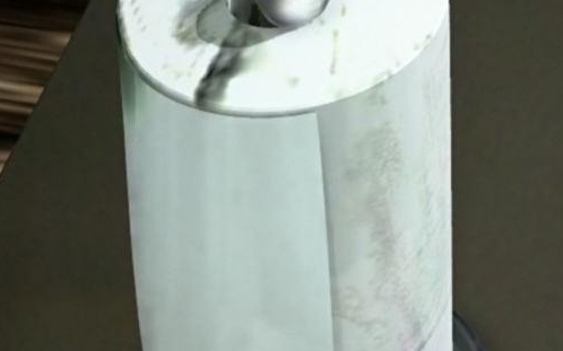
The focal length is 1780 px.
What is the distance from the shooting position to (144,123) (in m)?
0.728

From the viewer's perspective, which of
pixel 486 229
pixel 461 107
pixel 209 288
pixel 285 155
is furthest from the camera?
pixel 461 107

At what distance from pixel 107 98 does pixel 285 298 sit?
0.432 m

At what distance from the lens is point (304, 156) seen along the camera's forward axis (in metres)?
0.703

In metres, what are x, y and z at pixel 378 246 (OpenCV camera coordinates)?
(0.042, 0.031, 0.767)

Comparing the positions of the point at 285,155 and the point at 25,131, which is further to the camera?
the point at 25,131

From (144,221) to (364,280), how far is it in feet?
0.328

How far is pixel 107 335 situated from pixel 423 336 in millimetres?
245

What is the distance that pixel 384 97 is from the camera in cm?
70.6

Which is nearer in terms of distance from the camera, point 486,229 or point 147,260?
point 147,260

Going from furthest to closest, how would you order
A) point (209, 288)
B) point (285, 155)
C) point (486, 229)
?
point (486, 229) → point (209, 288) → point (285, 155)

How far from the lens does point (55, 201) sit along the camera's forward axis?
3.576 feet

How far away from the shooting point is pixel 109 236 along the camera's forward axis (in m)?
1.066

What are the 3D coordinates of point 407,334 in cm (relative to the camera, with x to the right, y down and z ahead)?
(5.8, 7.4, 82.1)

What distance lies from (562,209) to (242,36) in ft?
1.257

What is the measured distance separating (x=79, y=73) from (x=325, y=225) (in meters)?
0.478

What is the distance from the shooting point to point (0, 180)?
3.630 feet

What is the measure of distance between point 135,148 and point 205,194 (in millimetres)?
41

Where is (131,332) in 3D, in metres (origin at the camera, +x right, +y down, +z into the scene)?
(-0.085, 0.089, 1.014)

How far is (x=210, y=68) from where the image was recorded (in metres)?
0.713

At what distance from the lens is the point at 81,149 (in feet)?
3.671

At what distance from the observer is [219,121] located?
698mm

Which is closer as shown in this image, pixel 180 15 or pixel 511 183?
pixel 180 15
